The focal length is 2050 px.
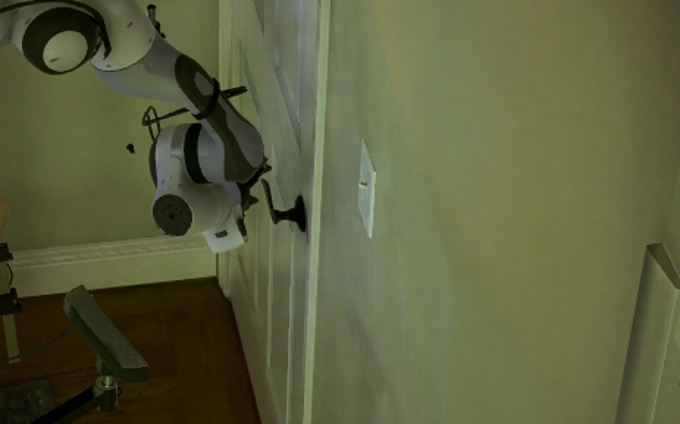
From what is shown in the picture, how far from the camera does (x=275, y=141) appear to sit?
376.0cm

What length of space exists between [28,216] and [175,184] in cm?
134.4

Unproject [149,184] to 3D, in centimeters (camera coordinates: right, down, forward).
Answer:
(-42.1, -6.2, 451.9)

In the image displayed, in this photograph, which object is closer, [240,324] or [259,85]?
[259,85]

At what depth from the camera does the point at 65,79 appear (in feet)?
14.065

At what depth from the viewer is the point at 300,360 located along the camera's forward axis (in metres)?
3.742

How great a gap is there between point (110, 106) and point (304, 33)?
107.1 centimetres

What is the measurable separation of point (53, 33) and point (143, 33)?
184 mm

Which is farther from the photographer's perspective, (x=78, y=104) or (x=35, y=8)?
(x=78, y=104)

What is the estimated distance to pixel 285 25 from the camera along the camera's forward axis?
11.538 feet

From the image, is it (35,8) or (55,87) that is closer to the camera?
(35,8)

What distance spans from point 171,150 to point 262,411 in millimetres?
1189

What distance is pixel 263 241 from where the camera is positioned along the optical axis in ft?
13.242

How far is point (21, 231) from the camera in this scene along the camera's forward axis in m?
4.530

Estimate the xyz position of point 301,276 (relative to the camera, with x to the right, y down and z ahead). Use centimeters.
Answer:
(-6.8, 11.4, 362.8)

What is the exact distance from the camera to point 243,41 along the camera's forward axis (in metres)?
4.026

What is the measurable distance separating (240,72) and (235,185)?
2.576ft

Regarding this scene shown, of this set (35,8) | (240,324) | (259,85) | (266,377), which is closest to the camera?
(35,8)

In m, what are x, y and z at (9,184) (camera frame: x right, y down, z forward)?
(-0.715, -0.060, 4.437)

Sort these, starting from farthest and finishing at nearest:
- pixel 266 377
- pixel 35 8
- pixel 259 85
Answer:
pixel 266 377
pixel 259 85
pixel 35 8

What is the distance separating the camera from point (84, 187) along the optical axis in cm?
448.6

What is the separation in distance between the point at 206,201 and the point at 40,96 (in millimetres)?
1144

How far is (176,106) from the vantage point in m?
4.394
